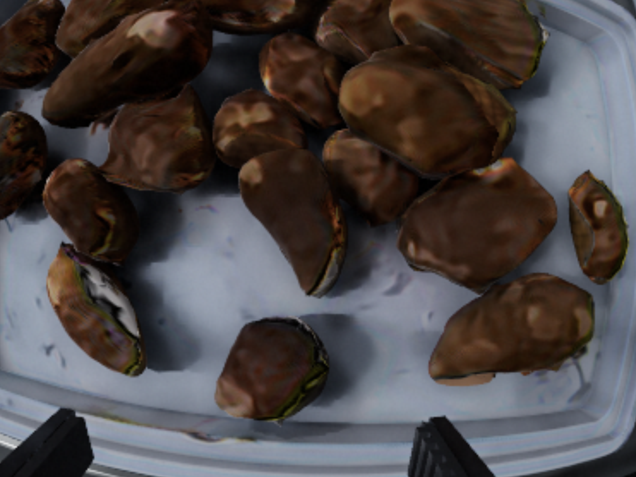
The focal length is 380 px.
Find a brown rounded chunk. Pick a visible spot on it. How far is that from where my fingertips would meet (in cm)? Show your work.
Where the fingertips would meet: at (245, 453), depth: about 6.8 cm
Brown rounded chunk: at (288, 347), depth: about 15.5 cm
Ahead = object depth - fingertip depth = 15.5 - 6.8 = 8.7 cm
Right of the fingertips: about 1.0 cm
Down from the fingertips: about -0.1 cm
Total distance = sqrt(ahead^2 + right^2 + down^2) = sqrt(8.7^2 + 1.0^2 + (-0.1)^2) = 8.8 cm
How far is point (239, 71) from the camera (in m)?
0.185
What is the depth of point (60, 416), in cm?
6.5
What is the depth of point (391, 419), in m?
0.187
